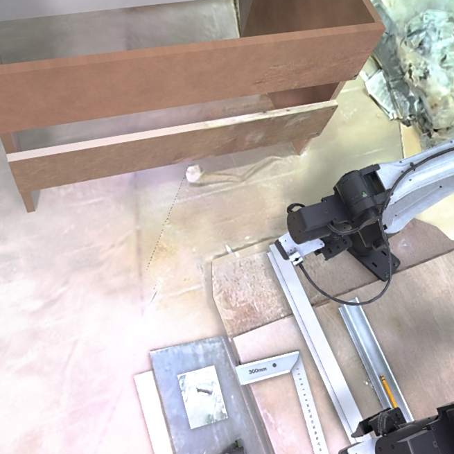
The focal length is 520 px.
Could a parallel gripper set to 0.16 m close around the small rectangular glossy plate?
yep
What distance separates the small rectangular glossy plate from the camera in m?
Maybe 1.022 m.
How far does the camera sit from the long light-tan strip near (147, 388) in m?
Somewhere near 0.997 m.
